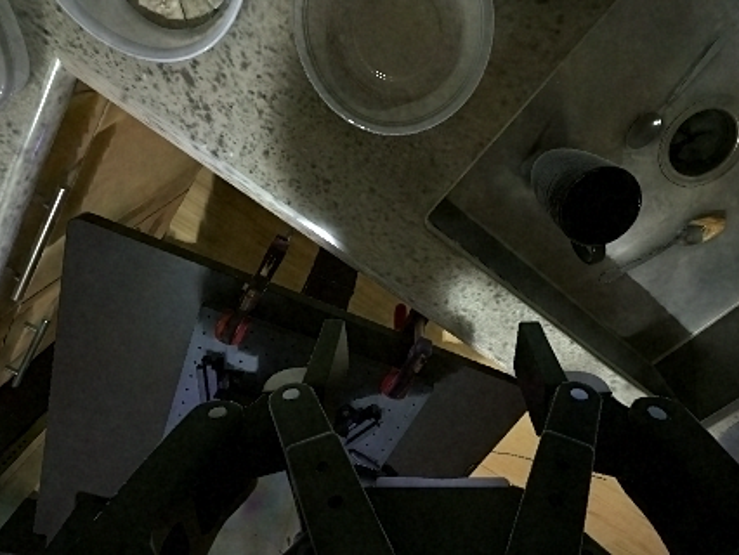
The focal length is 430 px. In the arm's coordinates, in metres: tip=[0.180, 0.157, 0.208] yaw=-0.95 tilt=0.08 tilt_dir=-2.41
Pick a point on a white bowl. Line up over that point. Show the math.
White bowl: pixel (122, 28)
Where the gripper would land: (423, 154)
Offset right in the image ~ -0.220 m
Offset up in the image ~ 0.105 m
Image right, in the arm's axes = (cos(yaw), sin(yaw)) = (cos(-0.95), sin(-0.95)) = (0.582, -0.813)
Image up, in the arm's axes = (-sin(yaw), cos(yaw)) = (0.813, 0.582)
Move = offset right * image right + offset up * image up = -0.220 * (0.582, -0.813) + 0.105 * (0.813, 0.582) = (-0.043, 0.240) m
New position = tip + move = (0.180, 0.157) + (-0.043, 0.240) = (0.137, 0.397) m
Distance to move = sqrt((-0.043)**2 + 0.240**2) = 0.244 m
Lined up already (within 0.02 m)? 0.244 >= 0.02, so no
